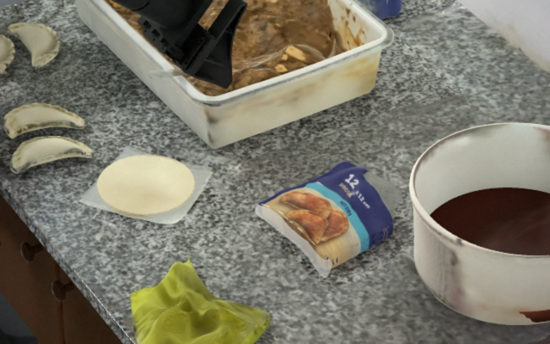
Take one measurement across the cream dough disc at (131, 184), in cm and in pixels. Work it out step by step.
Real size ≈ 11.9 cm
Edges: (97, 184), (195, 184)
Size in pixels = 195 - 97 = 98 px
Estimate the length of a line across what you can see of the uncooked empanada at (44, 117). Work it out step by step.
Real size ≈ 9.0 cm
Edges: (4, 123), (73, 113)
Size in pixels = sqrt((73 - 4)^2 + (123 - 113)^2) = 70 px
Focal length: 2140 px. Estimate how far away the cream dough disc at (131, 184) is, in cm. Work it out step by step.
Distance = focal length * real size / size in pixels = 2140 * 11.9 / 98 = 259.9 cm
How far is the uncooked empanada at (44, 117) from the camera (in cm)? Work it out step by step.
Distance = focal length * real size / size in pixels = 2140 * 9.0 / 70 = 275.1 cm
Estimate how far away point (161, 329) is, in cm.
235.2
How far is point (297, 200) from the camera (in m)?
2.550
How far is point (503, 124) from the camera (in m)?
2.532
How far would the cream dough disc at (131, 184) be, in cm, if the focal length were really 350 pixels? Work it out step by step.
Distance = focal length * real size / size in pixels = 350 * 11.9 / 98 = 42.5 cm
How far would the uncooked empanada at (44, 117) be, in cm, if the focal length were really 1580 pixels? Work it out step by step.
Distance = focal length * real size / size in pixels = 1580 * 9.0 / 70 = 203.1 cm
